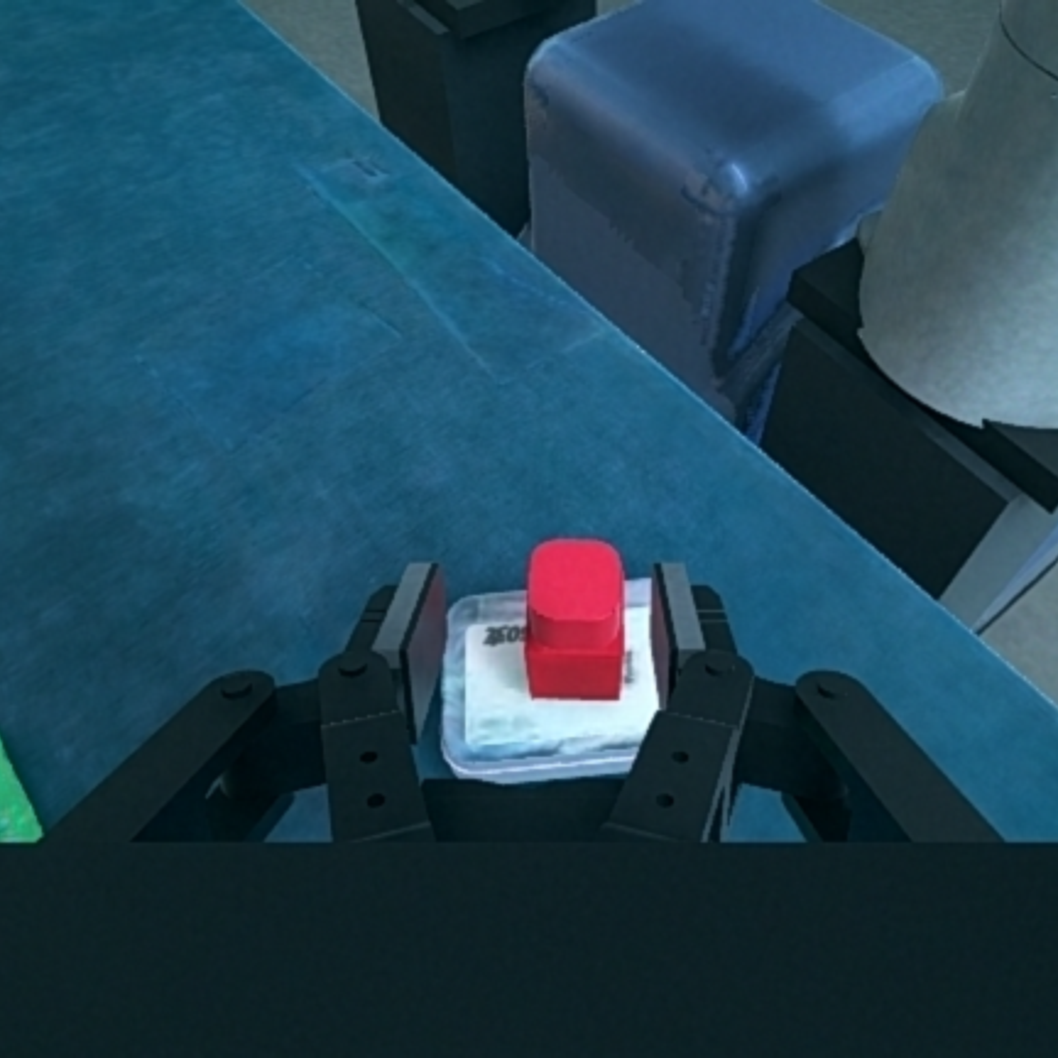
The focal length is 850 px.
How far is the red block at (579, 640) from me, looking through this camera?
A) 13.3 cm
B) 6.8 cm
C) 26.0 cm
C
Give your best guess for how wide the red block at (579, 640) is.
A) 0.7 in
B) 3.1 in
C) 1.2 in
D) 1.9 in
C
